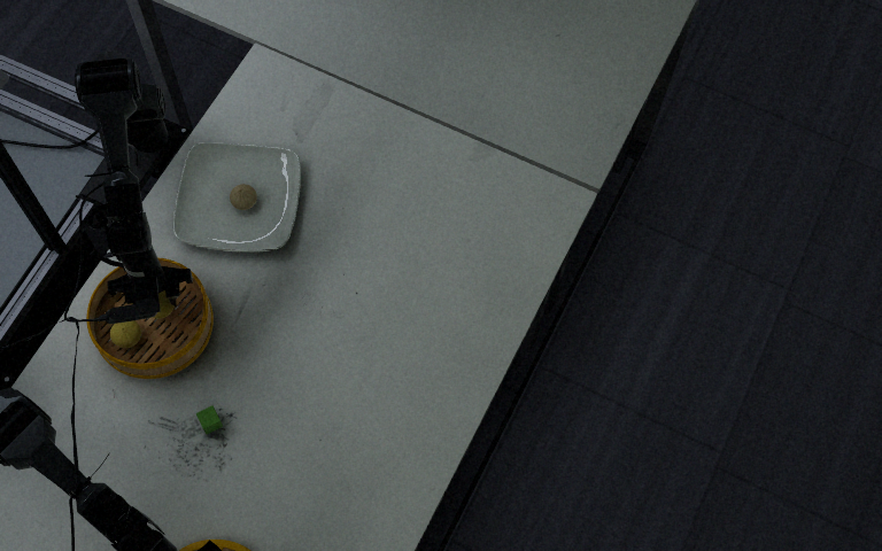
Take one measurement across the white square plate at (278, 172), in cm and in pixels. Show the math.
Actual size ≈ 23.6 cm
Opposite edges: (178, 191), (297, 204)
Size in the image = √((297 − 178)² + (204 − 191)²) = 120 px
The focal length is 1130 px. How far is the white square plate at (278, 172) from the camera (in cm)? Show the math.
Depth = focal length × actual size ÷ size in the image = 1130 × 23.6 ÷ 120 = 222.2 cm
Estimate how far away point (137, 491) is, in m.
1.977
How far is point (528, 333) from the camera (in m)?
2.811
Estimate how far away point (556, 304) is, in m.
2.963
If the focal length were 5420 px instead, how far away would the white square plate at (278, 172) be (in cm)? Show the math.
Depth = focal length × actual size ÷ size in the image = 5420 × 23.6 ÷ 120 = 1065.9 cm
